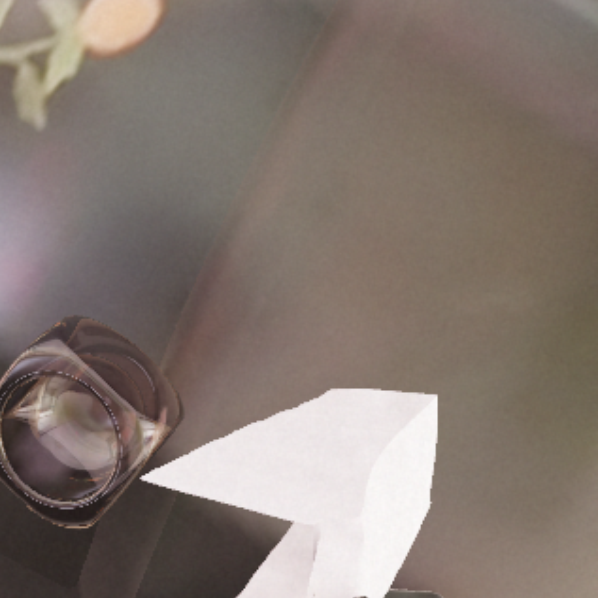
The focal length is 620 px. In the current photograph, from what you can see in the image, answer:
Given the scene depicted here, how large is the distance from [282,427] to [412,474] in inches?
1.53

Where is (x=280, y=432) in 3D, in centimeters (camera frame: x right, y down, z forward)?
(-0.5, 3.3, 15.2)

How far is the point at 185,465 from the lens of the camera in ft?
0.415

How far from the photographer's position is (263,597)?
149 mm

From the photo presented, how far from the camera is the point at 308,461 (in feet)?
0.427

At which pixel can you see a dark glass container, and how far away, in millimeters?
(83, 378), 197 millimeters

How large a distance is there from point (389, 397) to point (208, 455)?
7.8cm

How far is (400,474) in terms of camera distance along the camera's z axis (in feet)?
0.499

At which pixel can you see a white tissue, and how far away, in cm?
(340, 463), 12.9 cm

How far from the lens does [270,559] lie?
0.545 ft

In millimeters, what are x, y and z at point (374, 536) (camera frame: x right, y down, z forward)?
(16, 52, 128)

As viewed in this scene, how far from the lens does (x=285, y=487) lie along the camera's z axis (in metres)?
0.114

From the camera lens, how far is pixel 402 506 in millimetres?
154

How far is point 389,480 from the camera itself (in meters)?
0.142
